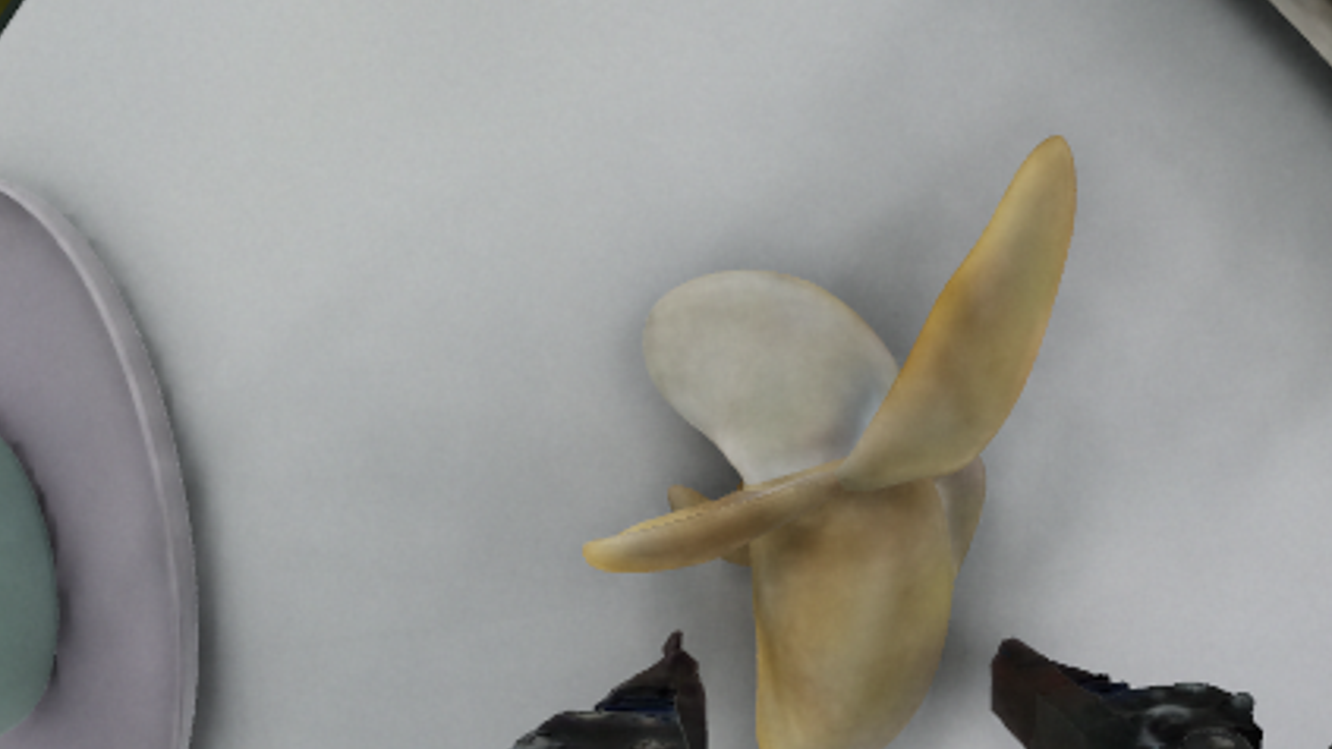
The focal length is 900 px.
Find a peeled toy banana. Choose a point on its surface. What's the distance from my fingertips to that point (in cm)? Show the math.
Where the fingertips would meet: at (842, 666), depth: about 19.1 cm
Peeled toy banana: at (804, 435), depth: about 16.4 cm
Ahead = object depth - fingertip depth = 16.4 - 19.1 = -2.7 cm
Right of the fingertips: about -1.2 cm
Down from the fingertips: about -4.9 cm
Distance = sqrt(ahead^2 + right^2 + down^2) = sqrt((-2.7)^2 + (-1.2)^2 + (-4.9)^2) = 5.7 cm
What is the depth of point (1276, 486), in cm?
18.7
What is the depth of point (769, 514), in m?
0.152
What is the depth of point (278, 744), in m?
0.231
